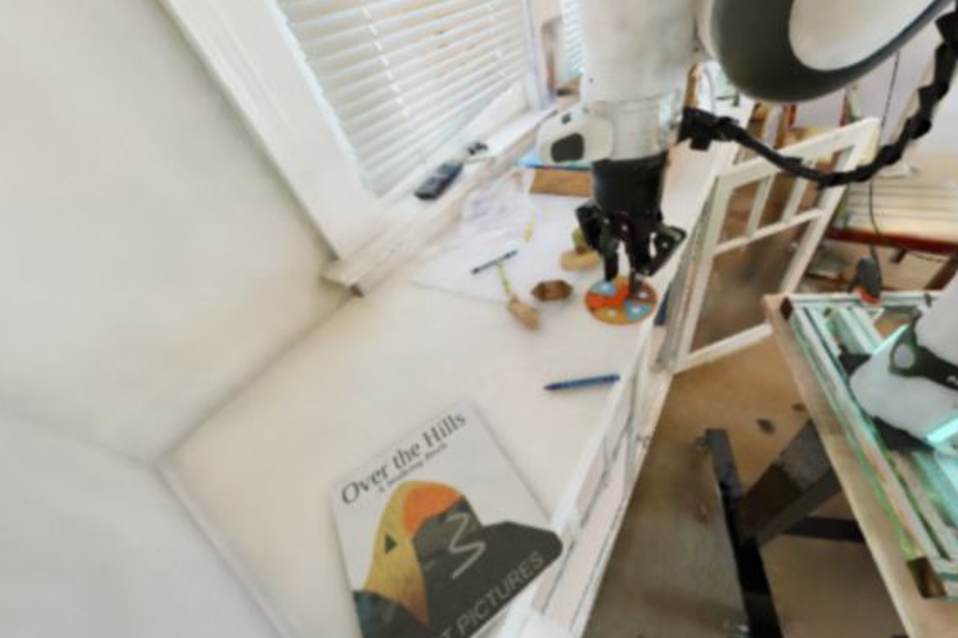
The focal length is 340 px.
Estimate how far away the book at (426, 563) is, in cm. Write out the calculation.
Actual span ≈ 18.3 cm
Endpoints: (361, 467), (476, 637)
Apparent span = √((476 - 361)² + (637 - 467)²) = 205 px
Distance from the camera = focal length · actual span / apparent span = 340 · 18.3 / 205 = 30.4 cm
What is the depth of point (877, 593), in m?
0.982
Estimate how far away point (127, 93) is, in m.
0.336
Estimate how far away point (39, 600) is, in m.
0.172
